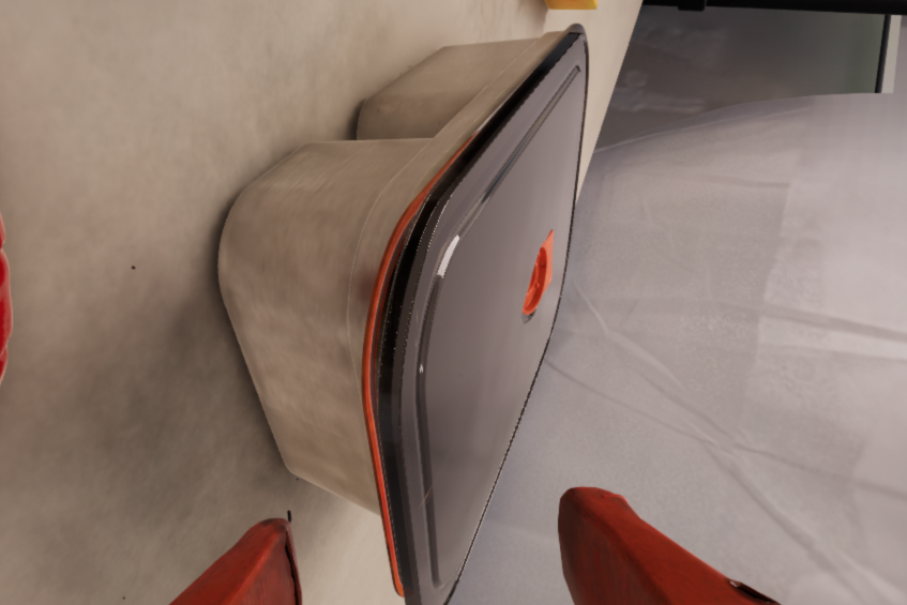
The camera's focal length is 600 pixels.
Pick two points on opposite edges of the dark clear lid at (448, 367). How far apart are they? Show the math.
True size ~ 15.2 cm
Edge pixels: (394, 586), (519, 86)
Size in pixels = sqrt((519 - 394)**2 + (586 - 86)**2) = 515 px
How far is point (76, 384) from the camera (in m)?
0.14
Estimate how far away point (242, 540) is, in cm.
10.6
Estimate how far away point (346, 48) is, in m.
0.21
